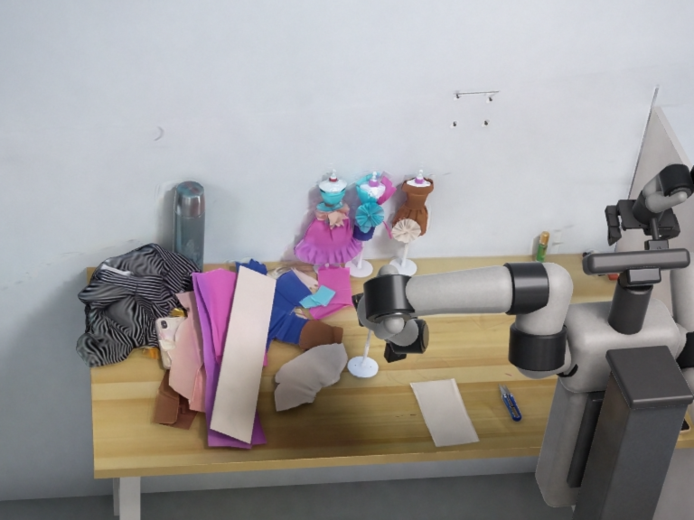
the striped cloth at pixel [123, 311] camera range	3.19 m.
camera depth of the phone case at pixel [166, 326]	3.21 m.
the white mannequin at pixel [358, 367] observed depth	3.18 m.
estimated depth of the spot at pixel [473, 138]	3.31 m.
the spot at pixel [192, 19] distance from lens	3.02 m.
